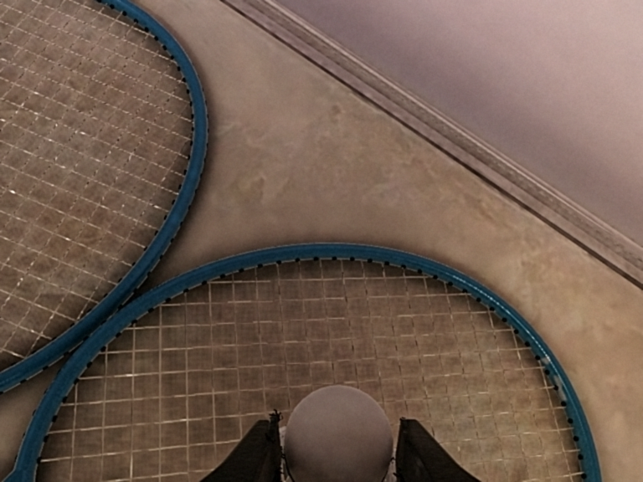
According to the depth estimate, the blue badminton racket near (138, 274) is 240 millimeters from the camera.
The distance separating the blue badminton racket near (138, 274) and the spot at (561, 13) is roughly 240 millimeters.
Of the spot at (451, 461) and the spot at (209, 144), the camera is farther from the spot at (209, 144).
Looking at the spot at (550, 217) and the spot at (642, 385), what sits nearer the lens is the spot at (642, 385).
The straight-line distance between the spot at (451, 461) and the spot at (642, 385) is 220 millimeters.
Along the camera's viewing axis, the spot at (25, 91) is 279 millimeters out.
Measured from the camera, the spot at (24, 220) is 244 millimeters away.
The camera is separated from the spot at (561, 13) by 272 millimeters.
